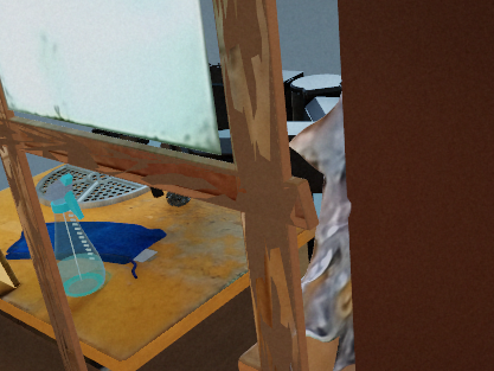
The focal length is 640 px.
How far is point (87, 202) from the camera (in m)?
1.324
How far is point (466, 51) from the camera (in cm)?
42.0
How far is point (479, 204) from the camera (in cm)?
45.9
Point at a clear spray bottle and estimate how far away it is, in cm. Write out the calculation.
Position in the image: (70, 236)
Edges: (56, 180), (88, 293)
Size in pixels = √((88 - 56)² + (293 - 180)²) = 117 px
Physical size ≈ 18.6 cm
Distance from the camera = focal length · physical size / size in pixels = 640 · 18.6 / 117 = 101.7 cm
